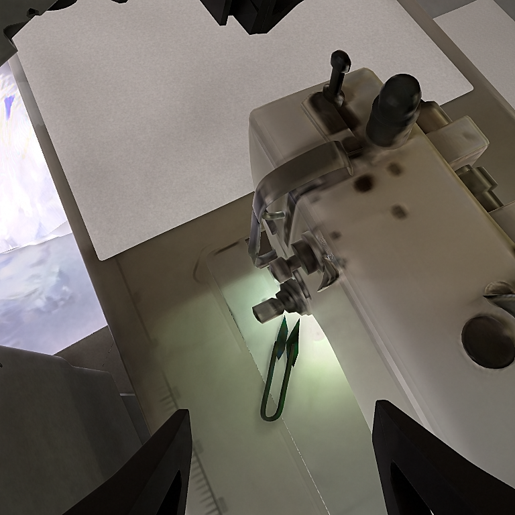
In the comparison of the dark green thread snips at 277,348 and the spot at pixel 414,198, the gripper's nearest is the spot at pixel 414,198.
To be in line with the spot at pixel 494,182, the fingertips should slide twelve centimetres to the right.
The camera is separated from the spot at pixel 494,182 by twenty-one centimetres.
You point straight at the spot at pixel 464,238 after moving nine centimetres to the right and three centimetres up.
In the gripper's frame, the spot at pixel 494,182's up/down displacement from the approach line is four centimetres up.
